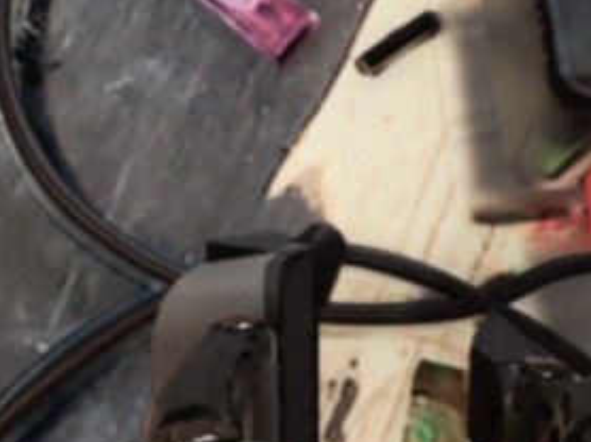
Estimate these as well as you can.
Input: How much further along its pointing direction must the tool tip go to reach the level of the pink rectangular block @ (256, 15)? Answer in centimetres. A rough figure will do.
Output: 8 centimetres
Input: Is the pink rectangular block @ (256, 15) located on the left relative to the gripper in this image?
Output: yes
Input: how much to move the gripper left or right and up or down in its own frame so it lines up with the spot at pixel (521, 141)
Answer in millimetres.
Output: right: 32 millimetres, up: 46 millimetres
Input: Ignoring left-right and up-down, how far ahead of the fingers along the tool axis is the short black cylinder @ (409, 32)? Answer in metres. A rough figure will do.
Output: 0.09 metres
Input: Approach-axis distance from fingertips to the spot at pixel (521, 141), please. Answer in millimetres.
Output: 29 millimetres
